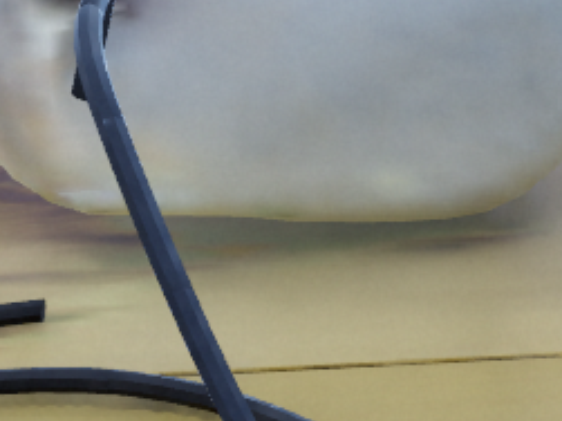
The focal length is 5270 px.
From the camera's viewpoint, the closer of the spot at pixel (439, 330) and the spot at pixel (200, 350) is the spot at pixel (200, 350).
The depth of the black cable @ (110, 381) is 87.5 centimeters.
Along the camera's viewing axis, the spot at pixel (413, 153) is 95.2 centimeters out.
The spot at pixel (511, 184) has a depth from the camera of 96.2 centimeters.
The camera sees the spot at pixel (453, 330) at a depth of 90.7 centimeters.
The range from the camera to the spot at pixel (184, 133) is 93.8 centimeters.
